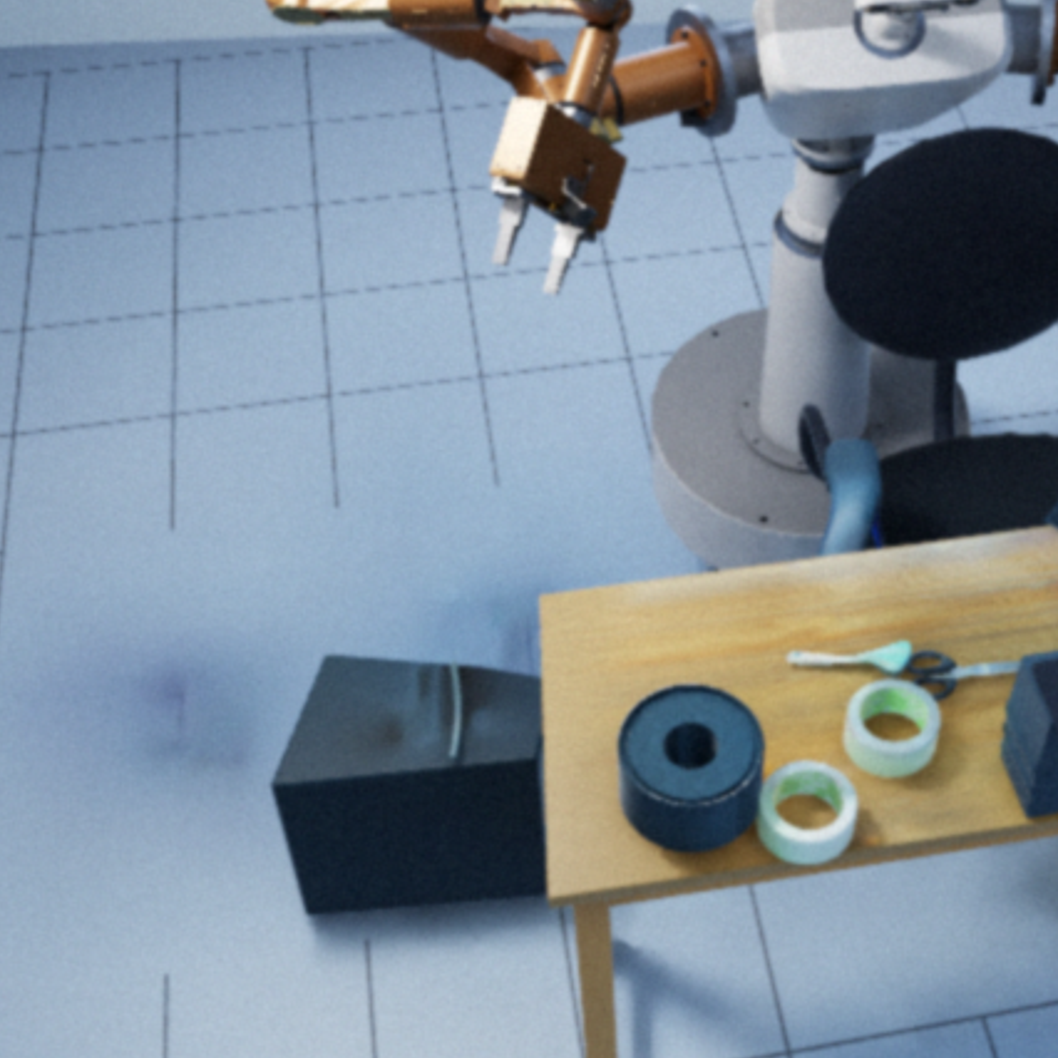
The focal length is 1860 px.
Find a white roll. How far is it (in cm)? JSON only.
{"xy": [838, 835], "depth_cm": 200.3}
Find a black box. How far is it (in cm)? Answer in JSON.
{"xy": [408, 771], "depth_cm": 259.1}
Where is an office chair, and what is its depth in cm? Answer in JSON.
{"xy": [940, 229], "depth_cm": 261.2}
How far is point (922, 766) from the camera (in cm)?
211.7
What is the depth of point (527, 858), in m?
2.77
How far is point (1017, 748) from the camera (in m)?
2.06
